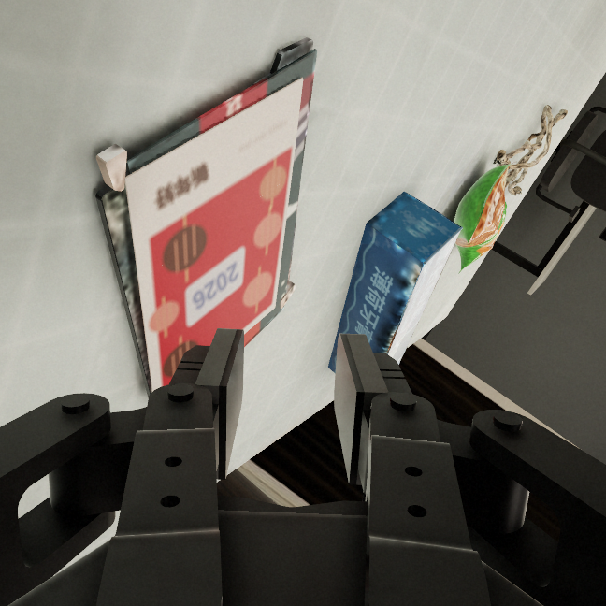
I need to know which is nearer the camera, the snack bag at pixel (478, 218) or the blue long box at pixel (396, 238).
The blue long box
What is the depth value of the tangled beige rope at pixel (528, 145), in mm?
Roughly 688mm
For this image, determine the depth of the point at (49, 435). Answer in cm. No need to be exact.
Roughly 10cm
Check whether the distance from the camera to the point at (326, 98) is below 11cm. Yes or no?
No
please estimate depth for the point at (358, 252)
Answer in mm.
Roughly 448mm
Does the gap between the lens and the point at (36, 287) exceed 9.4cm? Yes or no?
Yes
